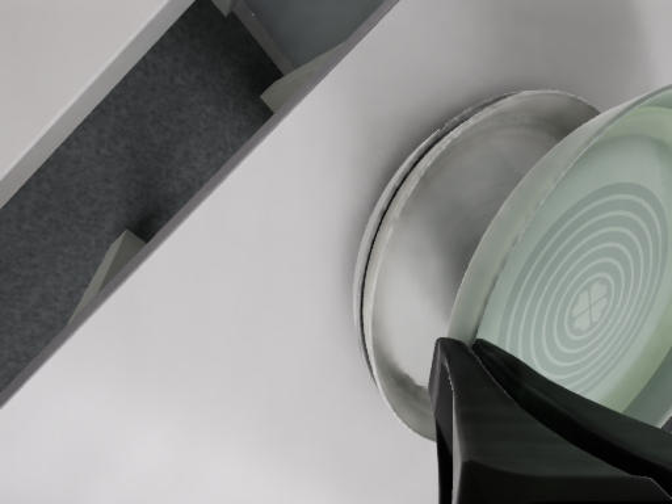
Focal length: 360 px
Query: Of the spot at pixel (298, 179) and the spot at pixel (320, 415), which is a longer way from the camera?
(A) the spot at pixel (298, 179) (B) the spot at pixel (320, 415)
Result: B
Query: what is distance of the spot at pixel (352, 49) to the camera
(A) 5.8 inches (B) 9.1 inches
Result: A
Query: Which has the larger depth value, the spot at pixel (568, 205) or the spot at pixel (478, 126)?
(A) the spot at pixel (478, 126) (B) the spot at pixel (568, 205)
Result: A
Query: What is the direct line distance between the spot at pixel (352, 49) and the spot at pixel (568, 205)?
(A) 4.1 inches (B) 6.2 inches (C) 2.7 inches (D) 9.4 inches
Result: A
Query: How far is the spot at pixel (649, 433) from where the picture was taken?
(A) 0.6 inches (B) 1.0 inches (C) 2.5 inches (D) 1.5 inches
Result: C
